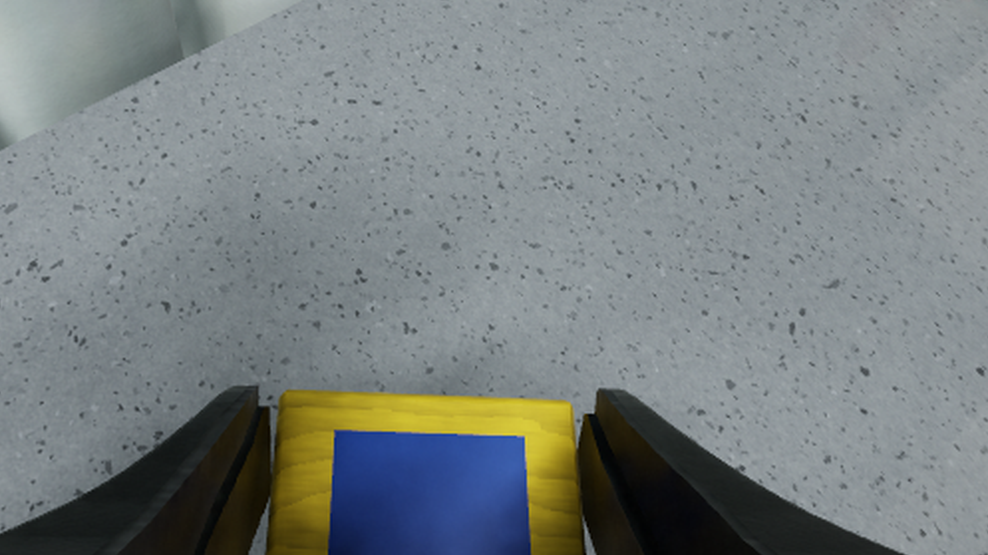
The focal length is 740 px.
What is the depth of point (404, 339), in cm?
20.5
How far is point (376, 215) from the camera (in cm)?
22.1
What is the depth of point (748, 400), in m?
0.20
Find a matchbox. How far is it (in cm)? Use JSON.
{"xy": [396, 540], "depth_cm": 10.8}
